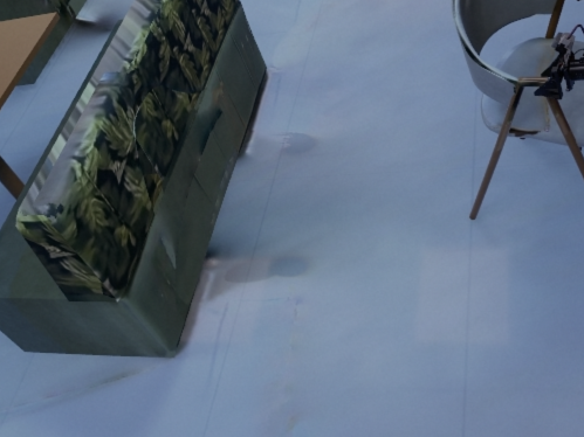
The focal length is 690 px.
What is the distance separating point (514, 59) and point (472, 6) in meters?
0.291

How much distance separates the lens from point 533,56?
2320 mm

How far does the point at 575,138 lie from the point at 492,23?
492 mm

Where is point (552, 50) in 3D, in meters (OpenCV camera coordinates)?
(0.875, -0.562, 2.314)

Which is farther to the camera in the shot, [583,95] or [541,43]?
[541,43]

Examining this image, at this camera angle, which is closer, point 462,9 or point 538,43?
point 462,9

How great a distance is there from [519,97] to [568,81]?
0.572ft

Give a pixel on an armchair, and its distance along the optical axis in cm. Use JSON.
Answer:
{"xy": [509, 103], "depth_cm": 206.7}

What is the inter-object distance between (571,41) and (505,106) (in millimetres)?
413

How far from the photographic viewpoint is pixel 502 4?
7.394 feet

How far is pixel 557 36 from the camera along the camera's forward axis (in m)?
1.835

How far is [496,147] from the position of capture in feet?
7.334

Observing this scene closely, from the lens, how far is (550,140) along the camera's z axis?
2.120 metres

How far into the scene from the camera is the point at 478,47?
2.238 metres

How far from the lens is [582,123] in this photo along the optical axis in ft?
6.864

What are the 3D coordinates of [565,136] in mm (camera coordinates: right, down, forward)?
(815, -245, 2057)

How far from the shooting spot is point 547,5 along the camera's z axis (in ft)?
7.416

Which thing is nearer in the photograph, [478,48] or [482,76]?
[482,76]
